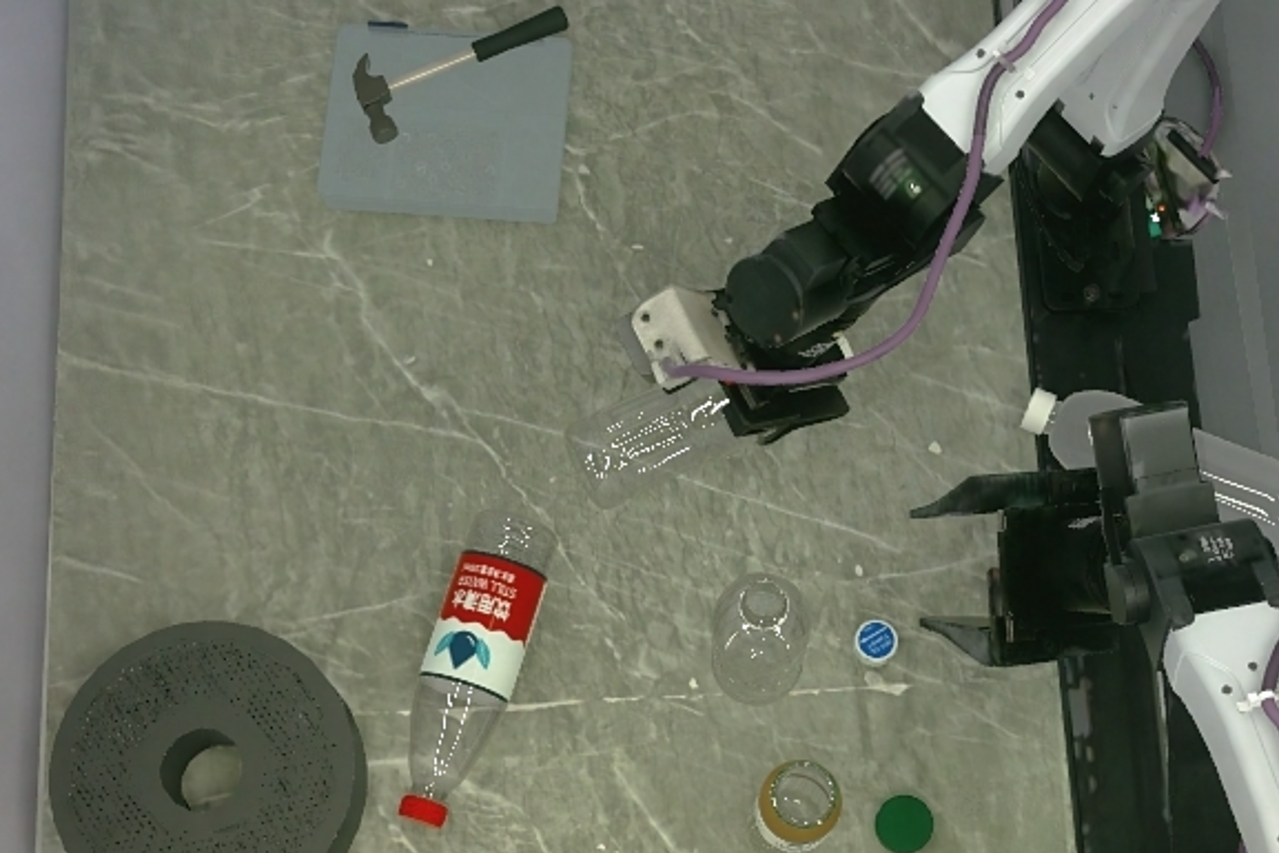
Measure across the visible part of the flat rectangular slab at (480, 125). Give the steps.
Actual size: about 17.7 cm
Opposite edges: (326, 111), (565, 134)
Size in the image = sqrt((565 - 326)^2 + (134 - 111)^2) = 240 px
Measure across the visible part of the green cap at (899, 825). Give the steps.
Actual size: about 4.1 cm
Opposite edges: (873, 825), (933, 825)
Size in the image = 933 - 873 = 60 px
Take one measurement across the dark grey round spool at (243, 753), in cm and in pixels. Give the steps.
Actual size: about 20.7 cm
Opposite edges: (51, 753), (365, 753)
Size in the image = 365 - 51 = 314 px
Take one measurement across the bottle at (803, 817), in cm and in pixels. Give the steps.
Actual size: about 5.0 cm
Opposite edges: (758, 795), (831, 831)
Size in the image = sqrt((831 - 758)^2 + (831 - 795)^2) = 81 px
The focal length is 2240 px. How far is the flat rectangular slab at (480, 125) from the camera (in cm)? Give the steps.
Depth = focal length * actual size / size in the image = 2240 * 17.7 / 240 = 165.2 cm
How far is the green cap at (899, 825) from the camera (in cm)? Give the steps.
Depth = focal length * actual size / size in the image = 2240 * 4.1 / 60 = 153.1 cm
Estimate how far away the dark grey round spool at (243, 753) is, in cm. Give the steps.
Depth = focal length * actual size / size in the image = 2240 * 20.7 / 314 = 147.7 cm
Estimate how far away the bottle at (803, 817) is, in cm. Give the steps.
Depth = focal length * actual size / size in the image = 2240 * 5.0 / 81 = 138.3 cm
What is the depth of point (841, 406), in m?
1.468
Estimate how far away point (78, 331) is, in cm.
162.8
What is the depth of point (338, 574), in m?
1.575
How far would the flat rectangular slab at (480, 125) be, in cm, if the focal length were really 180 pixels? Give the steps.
Depth = focal length * actual size / size in the image = 180 * 17.7 / 240 = 13.3 cm
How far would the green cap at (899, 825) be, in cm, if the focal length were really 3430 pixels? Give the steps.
Depth = focal length * actual size / size in the image = 3430 * 4.1 / 60 = 234.4 cm
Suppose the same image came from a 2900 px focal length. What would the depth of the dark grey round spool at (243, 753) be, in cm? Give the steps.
Depth = focal length * actual size / size in the image = 2900 * 20.7 / 314 = 191.2 cm
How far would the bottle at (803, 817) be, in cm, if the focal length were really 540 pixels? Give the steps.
Depth = focal length * actual size / size in the image = 540 * 5.0 / 81 = 33.3 cm
